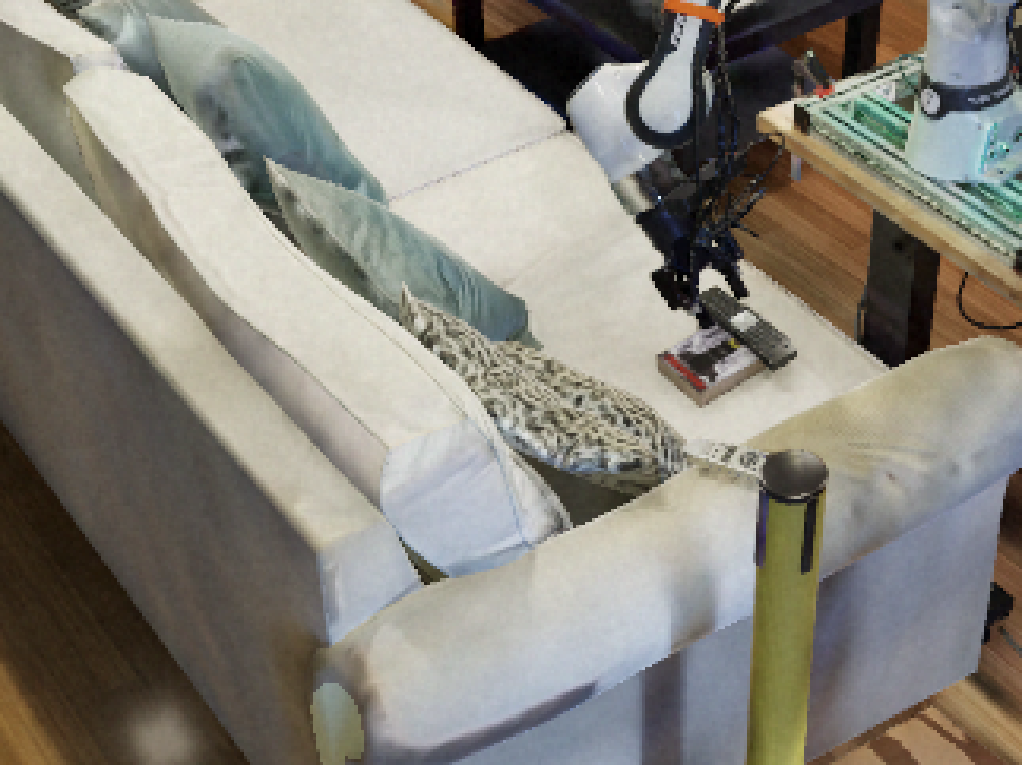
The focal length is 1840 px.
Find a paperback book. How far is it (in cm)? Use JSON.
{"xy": [691, 371], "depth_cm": 269.2}
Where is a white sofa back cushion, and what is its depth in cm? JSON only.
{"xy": [311, 317], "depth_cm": 226.3}
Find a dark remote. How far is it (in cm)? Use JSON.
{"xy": [751, 327], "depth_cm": 270.8}
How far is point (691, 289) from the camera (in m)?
2.338
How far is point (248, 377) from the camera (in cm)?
229.6
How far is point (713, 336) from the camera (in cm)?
273.7
